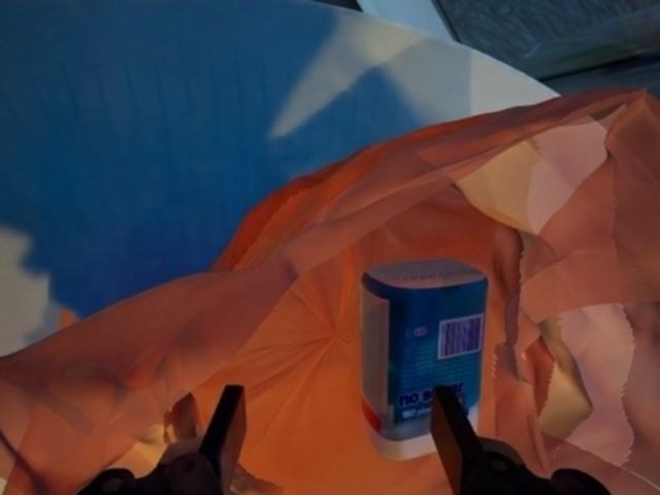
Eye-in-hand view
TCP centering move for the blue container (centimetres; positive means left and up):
(-3.7, 1.1)
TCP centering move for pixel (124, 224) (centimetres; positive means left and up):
(9.3, 6.8)
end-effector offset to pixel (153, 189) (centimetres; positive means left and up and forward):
(8.0, 8.3, 2.6)
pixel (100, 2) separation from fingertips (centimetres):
18.2
